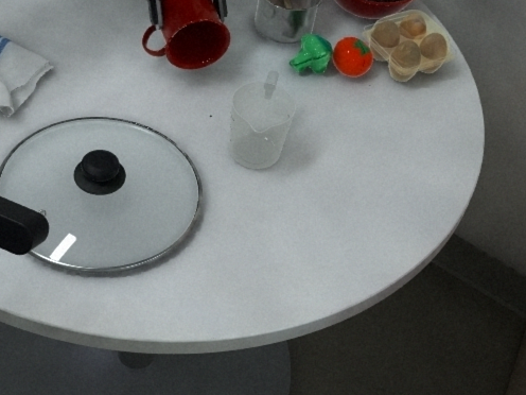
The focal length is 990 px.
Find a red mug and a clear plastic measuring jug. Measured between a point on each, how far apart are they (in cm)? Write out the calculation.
Red mug: pixel (183, 7), depth ≈ 130.3 cm
Clear plastic measuring jug: pixel (263, 143), depth ≈ 122.9 cm
Offset in the image plane ≈ 20.5 cm
Depth offset = 130.3 − 122.9 = 7.4 cm
Straight-line distance = √(offset in the image plane² + depth offset²) = √(20.5² + 7.4²) = 21.8 cm
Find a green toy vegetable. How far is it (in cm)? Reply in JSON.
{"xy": [315, 57], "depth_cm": 139.6}
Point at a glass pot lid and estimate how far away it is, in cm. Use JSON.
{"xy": [154, 198], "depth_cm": 117.5}
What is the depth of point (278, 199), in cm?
123.9
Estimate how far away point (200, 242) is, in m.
1.171
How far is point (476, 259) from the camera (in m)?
2.119
